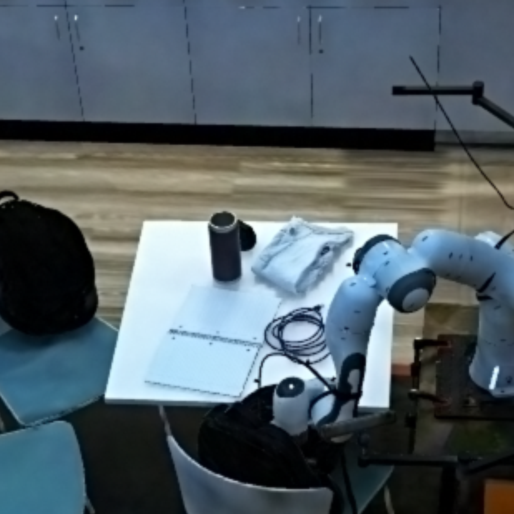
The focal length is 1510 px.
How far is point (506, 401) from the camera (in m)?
3.82
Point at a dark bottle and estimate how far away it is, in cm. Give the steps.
Location: (225, 243)
Edges: (222, 211), (227, 286)
Size in the image = √((227 - 222)² + (286 - 211)²) = 75 px
Actual size ≈ 21.9 cm
Distance = focal length × actual size / size in the image = 1510 × 21.9 / 75 = 440.9 cm
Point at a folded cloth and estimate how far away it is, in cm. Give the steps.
Location: (290, 263)
Edges: (279, 231), (324, 269)
Size in the image = √((324 - 279)² + (269 - 231)²) = 59 px
Actual size ≈ 17.0 cm
Distance = focal length × actual size / size in the image = 1510 × 17.0 / 59 = 435.1 cm
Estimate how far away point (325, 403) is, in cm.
366.8
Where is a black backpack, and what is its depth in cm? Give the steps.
Location: (32, 250)
Edges: (16, 194), (60, 334)
Size in the image = √((60 - 16)² + (334 - 194)²) = 147 px
Actual size ≈ 44.2 cm
Distance = focal length × actual size / size in the image = 1510 × 44.2 / 147 = 454.0 cm
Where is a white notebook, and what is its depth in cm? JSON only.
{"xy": [215, 345], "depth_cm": 416.7}
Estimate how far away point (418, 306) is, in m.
3.45
